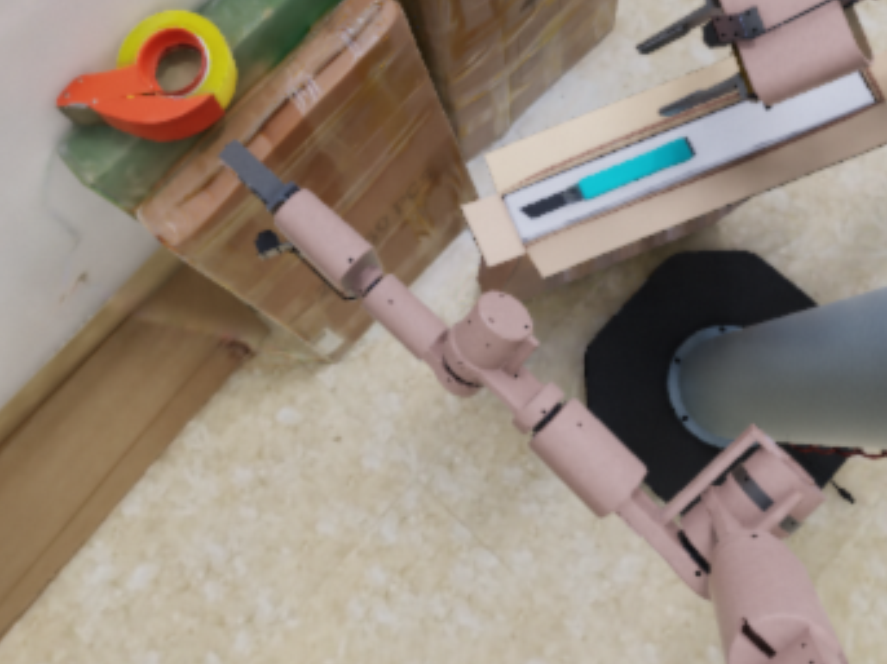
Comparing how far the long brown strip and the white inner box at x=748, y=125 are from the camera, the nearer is the white inner box.
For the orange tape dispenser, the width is 6.2in.
